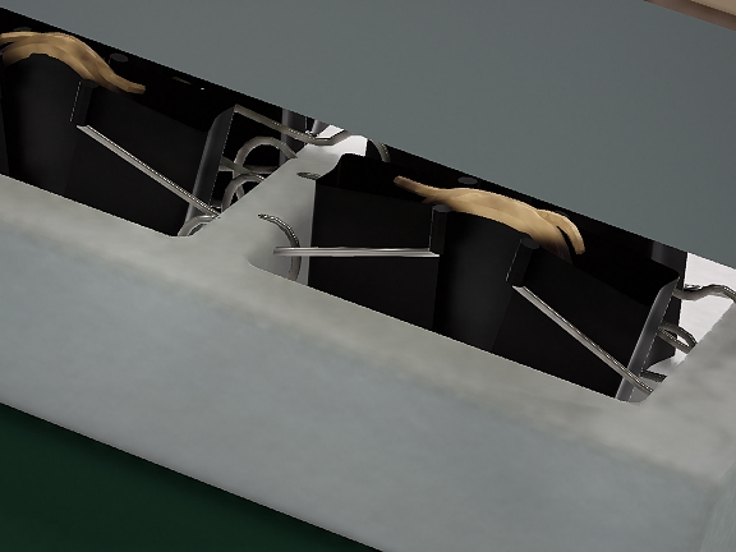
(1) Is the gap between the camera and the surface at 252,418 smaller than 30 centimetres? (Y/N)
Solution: N
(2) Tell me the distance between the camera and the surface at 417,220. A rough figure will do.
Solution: approximately 70 centimetres
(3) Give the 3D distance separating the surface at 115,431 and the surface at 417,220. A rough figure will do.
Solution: approximately 8 centimetres
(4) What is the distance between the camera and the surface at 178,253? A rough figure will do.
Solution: approximately 69 centimetres
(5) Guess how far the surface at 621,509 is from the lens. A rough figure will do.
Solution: approximately 65 centimetres
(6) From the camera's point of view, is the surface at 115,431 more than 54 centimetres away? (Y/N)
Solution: Y
